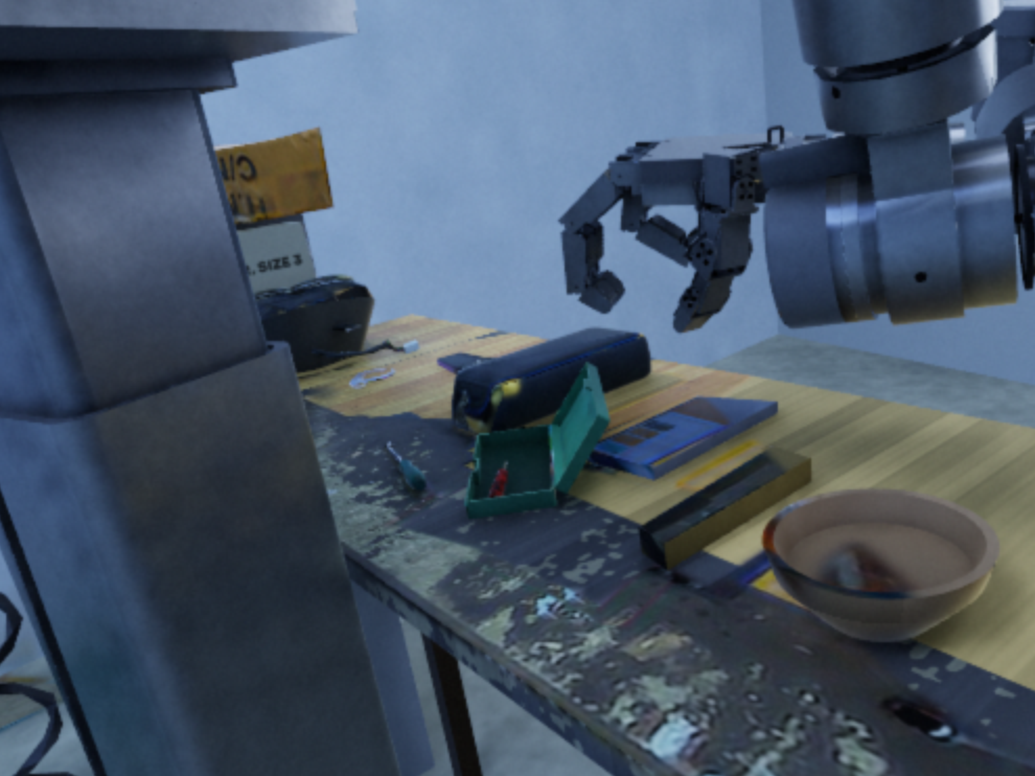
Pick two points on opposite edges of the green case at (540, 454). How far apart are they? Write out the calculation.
Physical size ≈ 12.8 cm
Opposite edges: (466, 504), (606, 410)
Size in pixels = √((606 − 466)² + (504 − 410)²) = 169 px
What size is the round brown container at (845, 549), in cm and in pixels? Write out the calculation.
Physical size ≈ 10.8 cm
Opposite edges: (769, 564), (995, 564)
Size in pixels = 995 − 769 = 226 px
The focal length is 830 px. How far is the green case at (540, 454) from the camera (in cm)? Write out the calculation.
Depth = focal length × physical size / size in pixels = 830 × 12.8 / 169 = 62.9 cm
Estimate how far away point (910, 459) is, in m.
0.64
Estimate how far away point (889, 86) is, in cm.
31.8
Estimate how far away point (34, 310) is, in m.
0.39
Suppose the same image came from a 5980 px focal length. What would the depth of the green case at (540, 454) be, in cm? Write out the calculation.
Depth = focal length × physical size / size in pixels = 5980 × 12.8 / 169 = 452.9 cm
